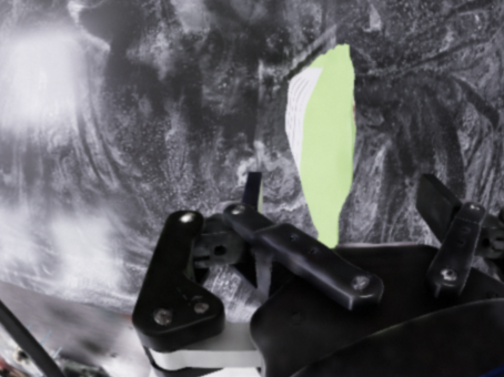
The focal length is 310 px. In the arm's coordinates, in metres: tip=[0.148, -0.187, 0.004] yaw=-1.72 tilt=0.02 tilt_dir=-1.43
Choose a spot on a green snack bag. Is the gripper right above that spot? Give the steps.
Green snack bag: at (326, 161)
Going straight down, the gripper lands at: (330, 155)
Error right in the picture ≈ -0.001 m
Error up in the picture ≈ -0.006 m
Picture right, in the arm's axes = (cos(yaw), sin(yaw)) = (cos(-1.72), sin(-1.72)) = (-0.149, -0.989)
Picture up, in the arm's axes = (-sin(yaw), cos(yaw)) = (0.989, -0.149)
Move = error right * picture right + error up * picture up = -0.001 * (-0.149, -0.989) + (-0.006) * (0.989, -0.149) = (-0.006, 0.002) m
Target = tip + move = (0.148, -0.187) + (-0.006, 0.002) = (0.142, -0.185) m
Distance to move = sqrt((-0.006)^2 + 0.002^2) = 0.006 m
Lined up (within 0.02 m)? 0.006 < 0.02, so yes
